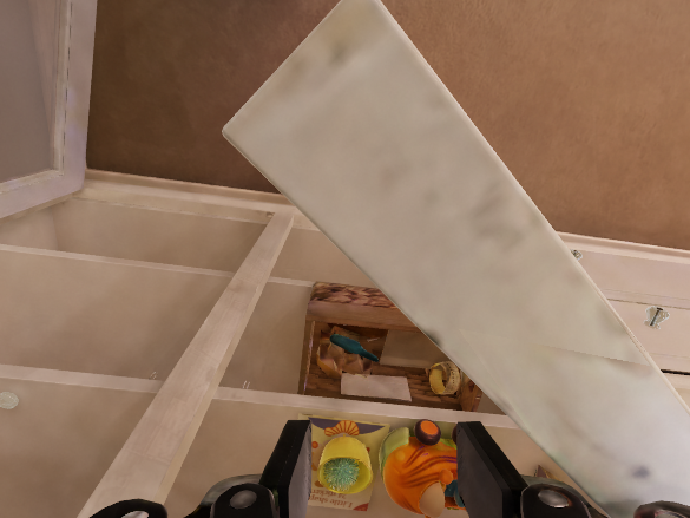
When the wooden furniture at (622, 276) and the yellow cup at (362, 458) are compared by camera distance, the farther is the wooden furniture.
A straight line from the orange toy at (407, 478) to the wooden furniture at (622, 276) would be 70.5 centimetres long.
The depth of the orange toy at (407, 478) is 39.9 centimetres.
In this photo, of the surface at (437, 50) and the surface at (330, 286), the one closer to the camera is the surface at (330, 286).
